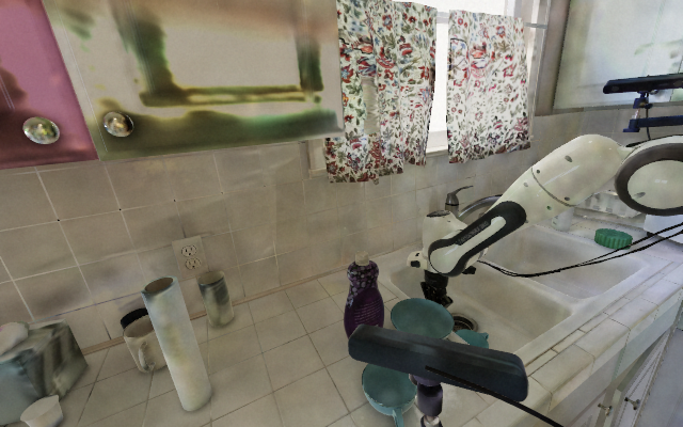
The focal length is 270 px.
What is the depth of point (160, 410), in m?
0.526
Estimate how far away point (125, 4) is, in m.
0.342
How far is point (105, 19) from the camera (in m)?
0.335
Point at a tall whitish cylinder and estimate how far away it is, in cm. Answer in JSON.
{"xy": [168, 317], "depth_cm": 45.5}
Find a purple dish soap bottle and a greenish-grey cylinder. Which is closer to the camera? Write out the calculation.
Purple dish soap bottle: pixel (355, 314), depth ≈ 58.9 cm
Greenish-grey cylinder: pixel (218, 293), depth ≈ 70.8 cm
Depths: 58.9 < 70.8
Closer: purple dish soap bottle
